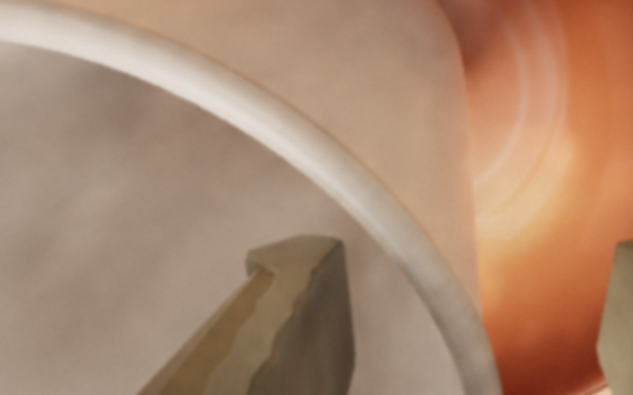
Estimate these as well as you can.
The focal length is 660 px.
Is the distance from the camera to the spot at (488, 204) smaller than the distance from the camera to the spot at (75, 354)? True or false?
False.
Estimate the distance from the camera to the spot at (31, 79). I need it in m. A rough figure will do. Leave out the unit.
0.12
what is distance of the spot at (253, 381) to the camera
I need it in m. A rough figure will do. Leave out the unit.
0.08
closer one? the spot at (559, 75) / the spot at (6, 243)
spot at (6, 243)
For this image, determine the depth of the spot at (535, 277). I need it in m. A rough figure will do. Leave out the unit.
0.20
